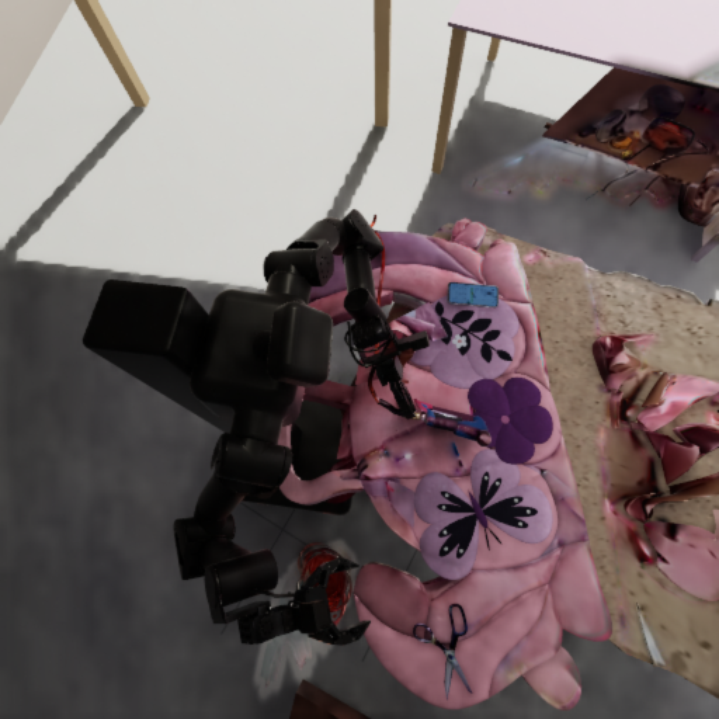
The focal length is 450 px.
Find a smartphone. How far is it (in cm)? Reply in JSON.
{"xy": [486, 299], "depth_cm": 144.0}
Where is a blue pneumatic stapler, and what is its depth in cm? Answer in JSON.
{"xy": [436, 420], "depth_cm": 119.9}
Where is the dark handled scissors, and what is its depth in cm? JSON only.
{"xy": [448, 674], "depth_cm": 110.0}
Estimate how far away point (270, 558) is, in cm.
86.0
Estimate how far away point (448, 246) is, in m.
1.533
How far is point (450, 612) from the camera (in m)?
1.137
